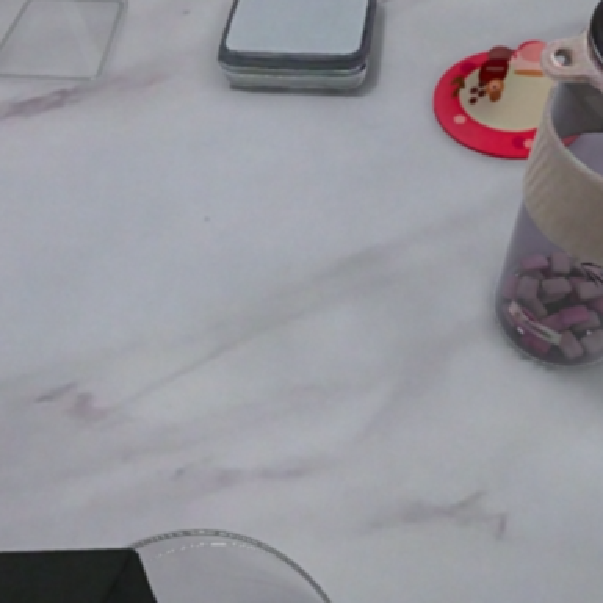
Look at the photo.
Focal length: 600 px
- The spot at pixel 544,154 and the spot at pixel 226,517: how much farther off is the second one? A rough figure will do.
- about 8 cm
- Is the spot at pixel 271,406 in front of the spot at pixel 461,176, as seen from the camera?
- yes
- Length of the straight line joining the spot at pixel 544,154 and the spot at pixel 461,176? A rough figure will do.
- about 18 cm
- Which is farther from the spot the photo was taken from, the spot at pixel 44,470 or the spot at pixel 476,180?
- the spot at pixel 476,180
- Depth reading at the spot at pixel 411,151? A rough figure will do.
- about 42 cm
- If you stretched a string from the spot at pixel 226,517 straight to the spot at pixel 476,180, how long would it be? A rough figure will do.
- about 27 cm
